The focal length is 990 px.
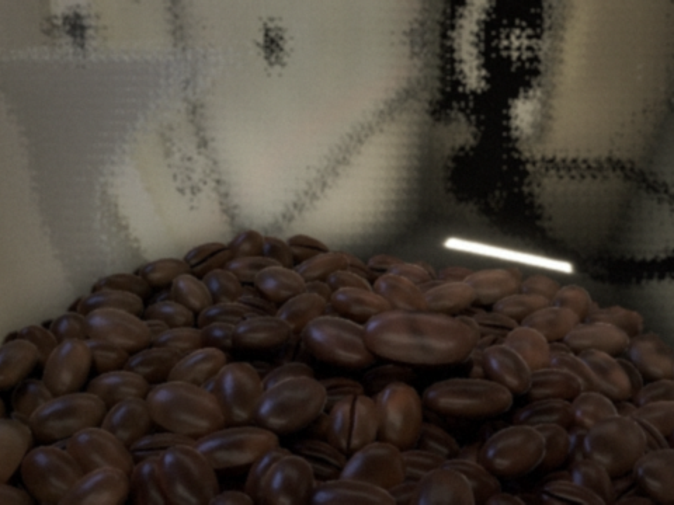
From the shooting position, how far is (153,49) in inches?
7.37

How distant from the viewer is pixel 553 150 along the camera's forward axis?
20.2 centimetres

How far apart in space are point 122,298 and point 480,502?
0.237ft

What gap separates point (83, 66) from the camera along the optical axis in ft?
0.59

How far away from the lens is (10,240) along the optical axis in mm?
167

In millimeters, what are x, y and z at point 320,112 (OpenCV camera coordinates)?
(-3, -29, 204)

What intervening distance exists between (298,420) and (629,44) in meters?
0.10

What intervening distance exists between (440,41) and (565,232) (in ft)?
0.15

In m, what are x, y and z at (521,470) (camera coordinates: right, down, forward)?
(0.027, 0.032, 0.143)

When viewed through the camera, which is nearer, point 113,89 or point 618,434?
point 618,434

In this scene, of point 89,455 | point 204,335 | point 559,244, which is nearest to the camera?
point 89,455

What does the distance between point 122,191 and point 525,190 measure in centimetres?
8.1

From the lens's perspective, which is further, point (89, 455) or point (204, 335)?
point (204, 335)

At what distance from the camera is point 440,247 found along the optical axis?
206mm

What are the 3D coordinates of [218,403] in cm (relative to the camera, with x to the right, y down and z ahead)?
(-1.8, 2.3, 14.8)

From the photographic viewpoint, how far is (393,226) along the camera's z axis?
0.21 metres

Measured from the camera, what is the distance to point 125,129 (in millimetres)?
186

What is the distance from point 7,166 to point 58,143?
0.01 m

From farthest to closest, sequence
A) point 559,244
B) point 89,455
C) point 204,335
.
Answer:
1. point 559,244
2. point 204,335
3. point 89,455

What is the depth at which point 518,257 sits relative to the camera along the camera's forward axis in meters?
0.20

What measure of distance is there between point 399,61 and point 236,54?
34 mm

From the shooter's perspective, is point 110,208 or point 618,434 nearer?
point 618,434

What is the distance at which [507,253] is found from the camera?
0.20 metres
